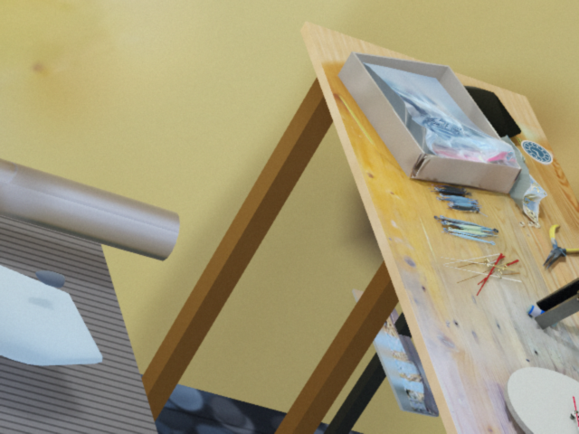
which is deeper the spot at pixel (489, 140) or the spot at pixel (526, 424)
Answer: The spot at pixel (489, 140)
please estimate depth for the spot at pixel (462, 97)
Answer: Approximately 12 feet
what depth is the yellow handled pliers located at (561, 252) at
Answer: Approximately 11 feet
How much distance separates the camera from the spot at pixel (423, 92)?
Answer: Approximately 12 feet
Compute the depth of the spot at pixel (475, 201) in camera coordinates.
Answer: Approximately 11 feet
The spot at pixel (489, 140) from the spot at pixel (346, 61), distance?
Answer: Approximately 1 foot
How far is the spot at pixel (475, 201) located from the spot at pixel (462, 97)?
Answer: Approximately 1 foot
